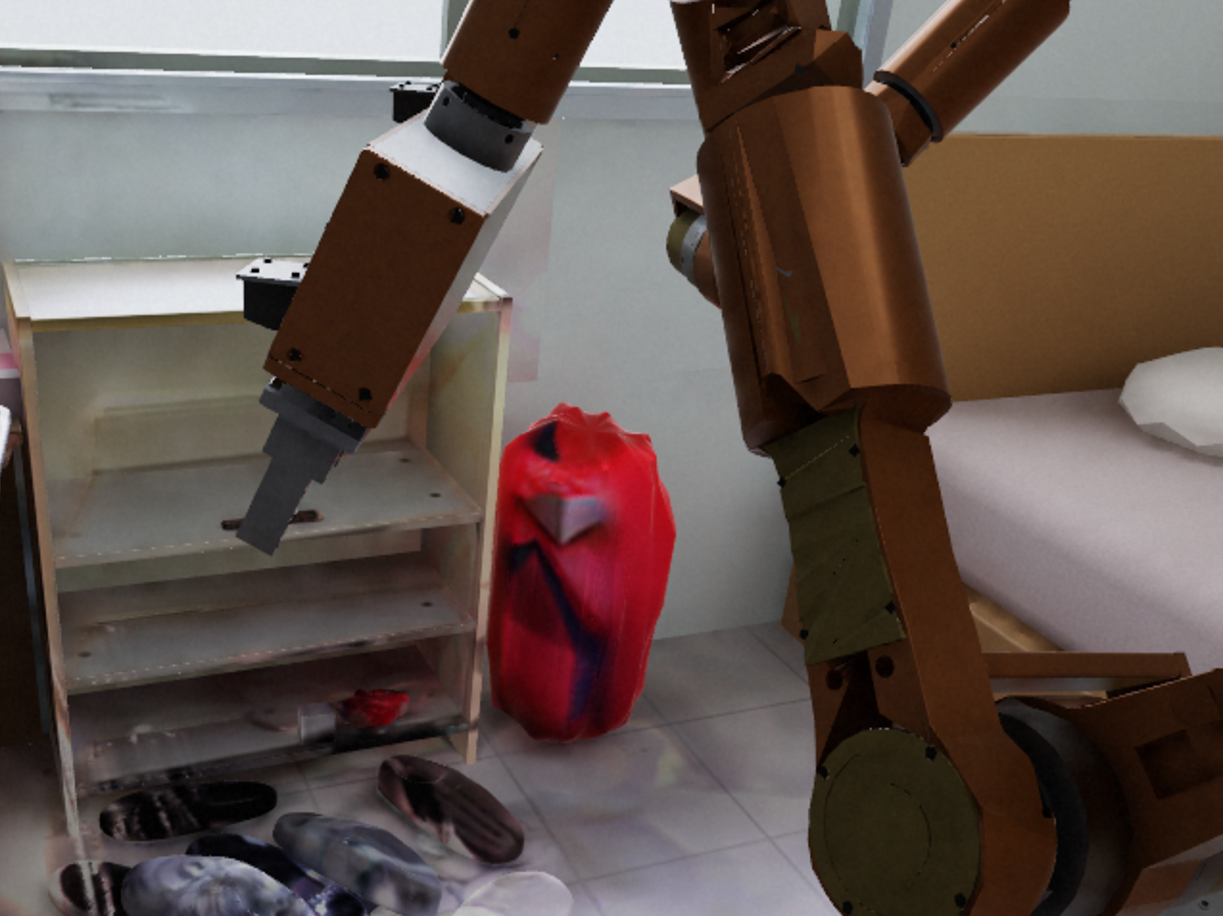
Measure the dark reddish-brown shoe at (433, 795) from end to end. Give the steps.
Real span ≈ 24.9 cm
Opposite edges: (382, 761), (521, 854)
Span in pixels = √((521 - 382)² + (854 - 761)²) = 167 px
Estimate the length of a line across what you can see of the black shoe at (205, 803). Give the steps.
Real span ≈ 24.2 cm
Opposite edges: (100, 825), (276, 790)
Span in pixels = √((276 - 100)² + (825 - 790)²) = 179 px
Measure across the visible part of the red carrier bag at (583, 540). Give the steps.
Real span ≈ 49.3 cm
Opposite edges: (568, 743), (593, 413)
Span in pixels = √((593 - 568)² + (743 - 413)²) = 331 px
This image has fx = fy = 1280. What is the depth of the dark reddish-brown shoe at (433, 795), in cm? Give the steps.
Distance = focal length × real span / span in pixels = 1280 × 24.9 / 167 = 190.9 cm
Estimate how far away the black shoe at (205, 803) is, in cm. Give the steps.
Distance = focal length × real span / span in pixels = 1280 × 24.2 / 179 = 173.1 cm
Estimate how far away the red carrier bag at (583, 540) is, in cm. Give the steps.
Distance = focal length × real span / span in pixels = 1280 × 49.3 / 331 = 190.6 cm
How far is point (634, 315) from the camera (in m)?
2.005
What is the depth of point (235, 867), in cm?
152.5
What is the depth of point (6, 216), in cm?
159.6
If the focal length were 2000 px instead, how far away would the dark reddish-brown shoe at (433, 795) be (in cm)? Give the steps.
Distance = focal length × real span / span in pixels = 2000 × 24.9 / 167 = 298.2 cm
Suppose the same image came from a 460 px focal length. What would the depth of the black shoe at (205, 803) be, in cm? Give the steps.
Distance = focal length × real span / span in pixels = 460 × 24.2 / 179 = 62.2 cm
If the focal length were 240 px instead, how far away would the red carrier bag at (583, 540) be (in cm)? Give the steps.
Distance = focal length × real span / span in pixels = 240 × 49.3 / 331 = 35.7 cm
